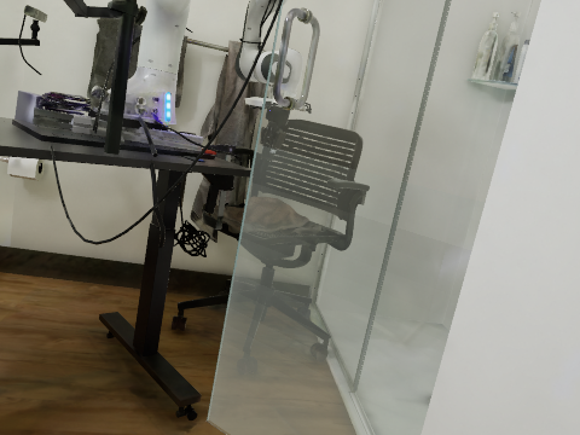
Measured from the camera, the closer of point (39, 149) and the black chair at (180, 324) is point (39, 149).
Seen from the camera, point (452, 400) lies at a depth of 0.8 meters.
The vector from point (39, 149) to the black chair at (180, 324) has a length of 1.1 meters.
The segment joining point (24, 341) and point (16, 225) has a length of 0.7 meters.
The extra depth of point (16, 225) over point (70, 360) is 0.5 meters.
